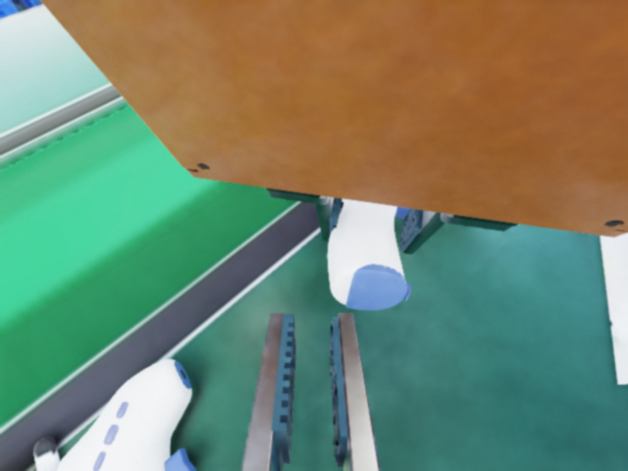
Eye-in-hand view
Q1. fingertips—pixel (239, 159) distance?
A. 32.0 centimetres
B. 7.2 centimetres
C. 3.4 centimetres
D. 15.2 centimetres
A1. B.

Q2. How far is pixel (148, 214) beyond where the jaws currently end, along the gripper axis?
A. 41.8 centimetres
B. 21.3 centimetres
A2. B.

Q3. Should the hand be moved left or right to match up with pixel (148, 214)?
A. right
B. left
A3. B.

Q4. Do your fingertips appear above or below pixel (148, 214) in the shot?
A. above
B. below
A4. B.

